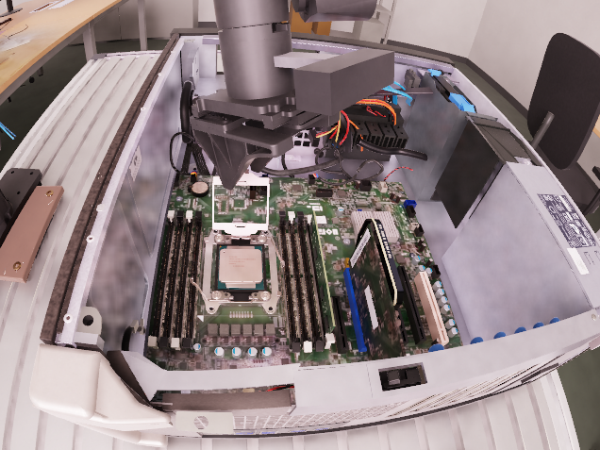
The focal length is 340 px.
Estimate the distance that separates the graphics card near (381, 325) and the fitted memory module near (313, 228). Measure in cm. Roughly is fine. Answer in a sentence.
The graphics card near (381, 325) and the fitted memory module near (313, 228) sit about 13 centimeters from each other.
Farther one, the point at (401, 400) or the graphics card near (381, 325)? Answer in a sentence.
Between the point at (401, 400) and the graphics card near (381, 325), the more distant from the lens is the graphics card near (381, 325).
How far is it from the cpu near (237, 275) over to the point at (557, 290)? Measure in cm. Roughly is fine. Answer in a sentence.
Between the cpu near (237, 275) and the point at (557, 290), the distance is 29 centimeters.
